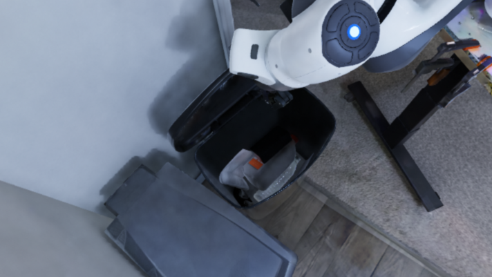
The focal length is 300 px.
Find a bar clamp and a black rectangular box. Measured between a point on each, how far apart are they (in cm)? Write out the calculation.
Bar clamp: pixel (463, 86), depth: about 76.2 cm
Black rectangular box: pixel (266, 154), depth: about 109.4 cm
Offset in the image plane: about 51.9 cm
Depth offset = 109.4 - 76.2 = 33.2 cm
Total distance = sqrt(offset in the image plane^2 + depth offset^2) = sqrt(51.9^2 + 33.2^2) = 61.6 cm
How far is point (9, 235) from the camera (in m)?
0.418
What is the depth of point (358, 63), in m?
0.327
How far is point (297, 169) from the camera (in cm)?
125.3
